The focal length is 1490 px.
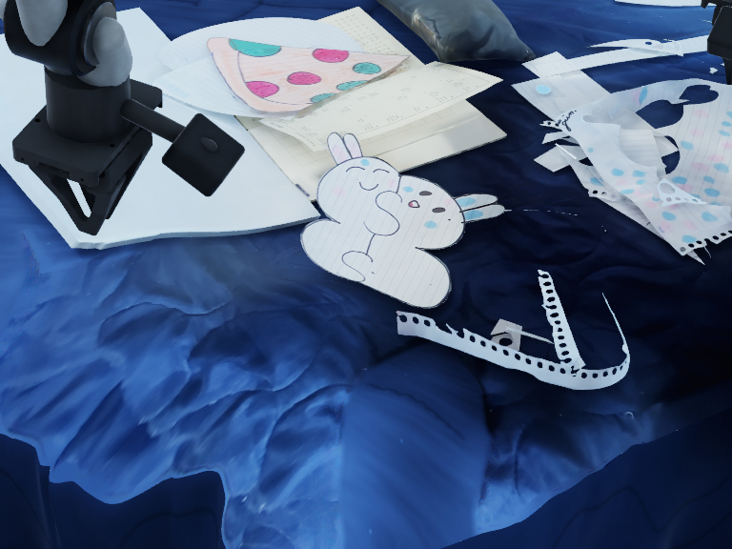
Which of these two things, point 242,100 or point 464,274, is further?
point 242,100

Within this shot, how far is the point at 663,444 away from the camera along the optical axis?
43.44 inches

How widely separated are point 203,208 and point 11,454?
255 mm

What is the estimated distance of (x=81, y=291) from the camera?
1.15 metres

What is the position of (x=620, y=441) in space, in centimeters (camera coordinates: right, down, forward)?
(18.7, 12.3, 109.1)

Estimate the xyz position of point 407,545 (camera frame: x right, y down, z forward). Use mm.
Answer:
(29, 187, 1025)

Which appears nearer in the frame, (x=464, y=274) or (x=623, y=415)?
(x=623, y=415)

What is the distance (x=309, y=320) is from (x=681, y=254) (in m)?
0.33

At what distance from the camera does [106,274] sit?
1.15m

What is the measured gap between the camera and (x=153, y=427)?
1097 mm

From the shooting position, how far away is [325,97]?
135.0 cm

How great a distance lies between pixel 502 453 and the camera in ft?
3.52

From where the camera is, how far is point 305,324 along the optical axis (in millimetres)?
1119

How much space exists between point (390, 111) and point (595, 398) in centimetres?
35.3

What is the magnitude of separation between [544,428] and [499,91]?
1.464ft

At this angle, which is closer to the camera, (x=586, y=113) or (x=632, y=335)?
(x=632, y=335)

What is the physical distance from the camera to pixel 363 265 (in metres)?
1.19
